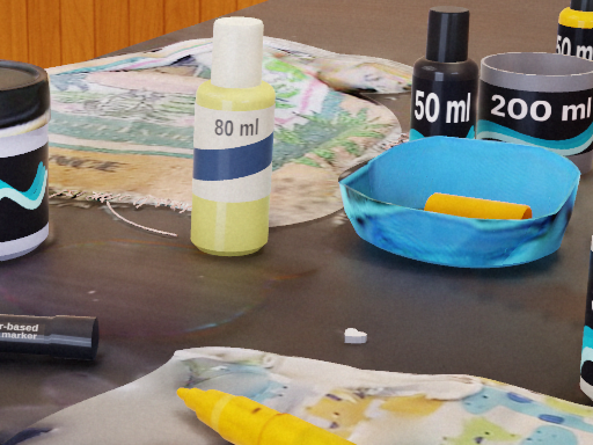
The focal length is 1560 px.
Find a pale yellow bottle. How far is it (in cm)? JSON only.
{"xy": [219, 203], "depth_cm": 66.7}
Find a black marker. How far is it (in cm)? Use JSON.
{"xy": [41, 340], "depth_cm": 55.5}
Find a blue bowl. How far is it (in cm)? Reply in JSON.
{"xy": [518, 177], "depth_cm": 71.3}
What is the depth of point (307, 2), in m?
1.322
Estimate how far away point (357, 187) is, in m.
0.715
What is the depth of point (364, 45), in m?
1.144
